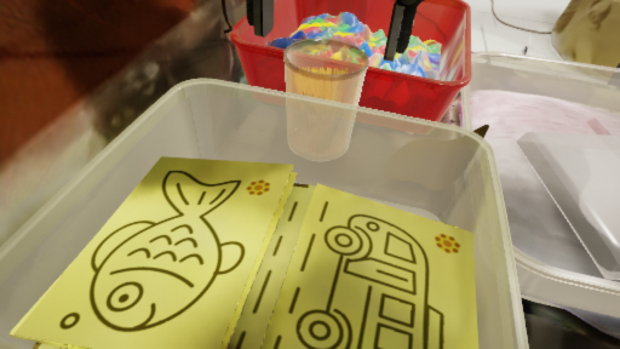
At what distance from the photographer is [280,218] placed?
0.694 feet

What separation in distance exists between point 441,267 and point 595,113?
11.75 inches

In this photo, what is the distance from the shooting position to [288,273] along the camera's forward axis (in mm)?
185

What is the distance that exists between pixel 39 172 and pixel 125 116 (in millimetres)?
59

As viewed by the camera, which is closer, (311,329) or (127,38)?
(311,329)

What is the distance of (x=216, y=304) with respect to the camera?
0.165 m

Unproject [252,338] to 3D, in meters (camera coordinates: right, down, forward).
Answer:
(-0.022, 0.062, 0.158)

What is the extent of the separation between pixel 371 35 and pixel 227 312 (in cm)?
38.3

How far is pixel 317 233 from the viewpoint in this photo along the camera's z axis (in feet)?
0.671

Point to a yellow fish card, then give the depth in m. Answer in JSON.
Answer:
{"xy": [183, 251], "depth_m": 0.189}

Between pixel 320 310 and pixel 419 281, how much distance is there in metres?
0.049

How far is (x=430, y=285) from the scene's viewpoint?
19.0 cm

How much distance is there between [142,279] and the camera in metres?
0.178

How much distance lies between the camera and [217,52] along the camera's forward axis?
1.075 feet

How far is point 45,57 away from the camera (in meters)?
0.194

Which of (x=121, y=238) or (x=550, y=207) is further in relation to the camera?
(x=550, y=207)

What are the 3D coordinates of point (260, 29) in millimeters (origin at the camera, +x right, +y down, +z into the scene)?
(-34, -100, 290)

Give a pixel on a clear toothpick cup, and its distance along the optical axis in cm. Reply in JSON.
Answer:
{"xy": [310, 53], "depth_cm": 31.8}

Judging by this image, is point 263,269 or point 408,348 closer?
point 408,348
